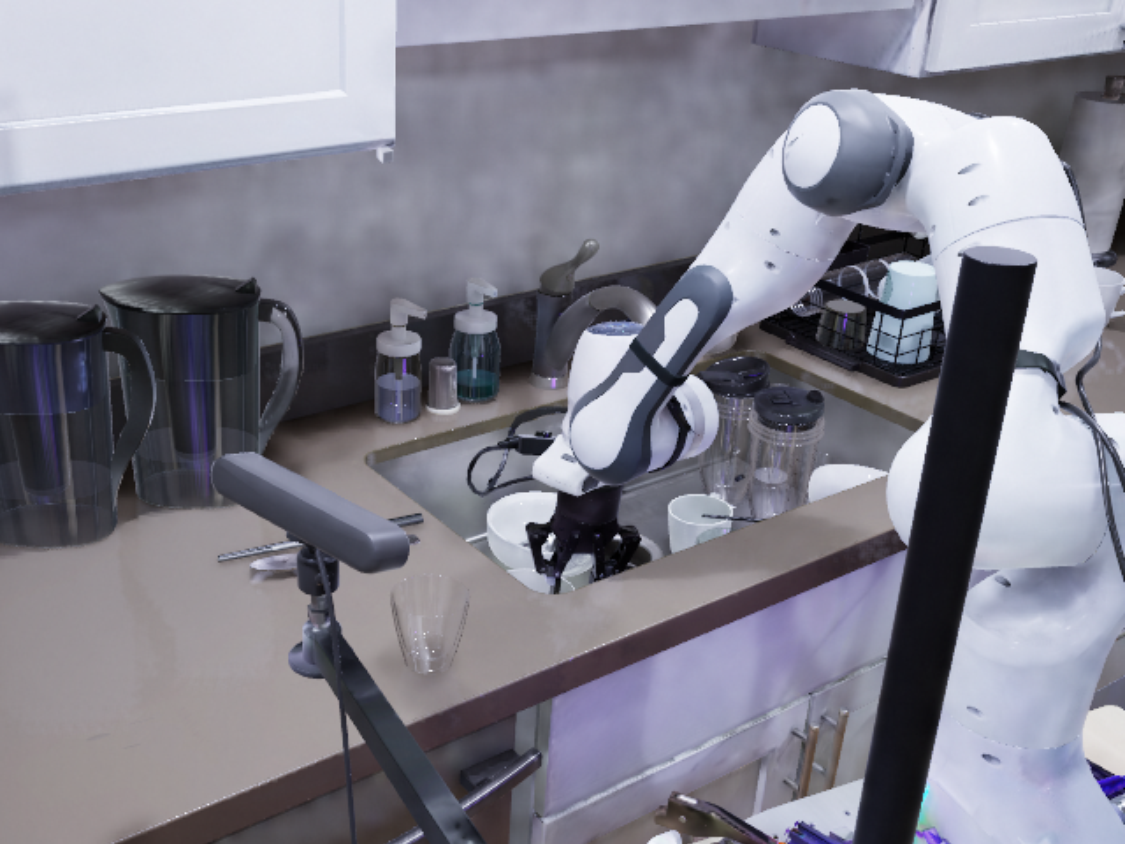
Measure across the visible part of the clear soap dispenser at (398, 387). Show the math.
Physical span ~ 9.2 cm
Edges: (398, 356), (398, 423)
Apparent span = 423 - 356 = 67 px
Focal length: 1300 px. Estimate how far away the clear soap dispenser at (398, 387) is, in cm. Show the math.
Depth = focal length * physical span / apparent span = 1300 * 9.2 / 67 = 178.5 cm
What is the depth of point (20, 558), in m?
1.406
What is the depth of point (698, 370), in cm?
196.2
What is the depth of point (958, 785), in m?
1.017
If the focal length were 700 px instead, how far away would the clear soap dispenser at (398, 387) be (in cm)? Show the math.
Depth = focal length * physical span / apparent span = 700 * 9.2 / 67 = 96.1 cm
